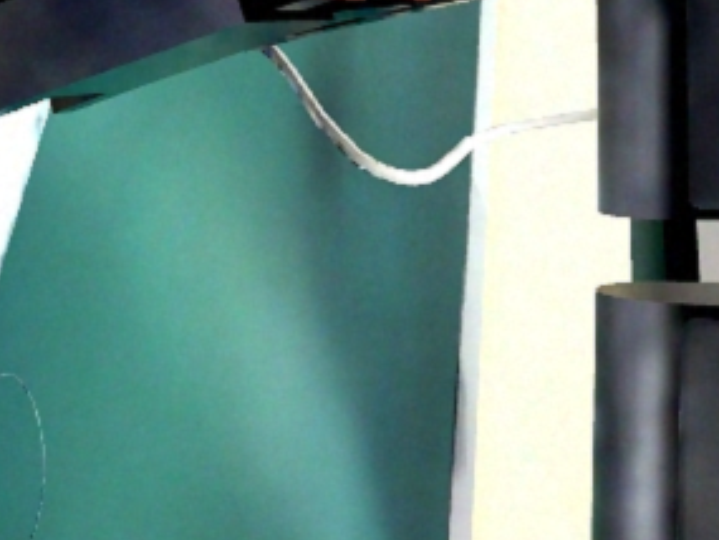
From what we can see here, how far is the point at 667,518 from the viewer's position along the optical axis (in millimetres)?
145

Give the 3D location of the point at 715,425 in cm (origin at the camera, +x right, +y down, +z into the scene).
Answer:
(3.1, 1.3, 14.1)

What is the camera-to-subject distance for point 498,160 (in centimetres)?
99.0

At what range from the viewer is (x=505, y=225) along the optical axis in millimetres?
984

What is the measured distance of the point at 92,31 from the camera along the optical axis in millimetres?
271

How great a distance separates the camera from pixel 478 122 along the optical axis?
3.128 feet

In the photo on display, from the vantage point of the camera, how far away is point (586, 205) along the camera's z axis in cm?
124.9

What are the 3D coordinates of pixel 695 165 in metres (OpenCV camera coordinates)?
(0.030, -0.010, 0.142)

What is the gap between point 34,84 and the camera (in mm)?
279

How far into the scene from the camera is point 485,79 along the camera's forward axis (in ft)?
3.24

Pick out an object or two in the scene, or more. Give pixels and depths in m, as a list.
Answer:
- white cord (389, 172): 0.355 m
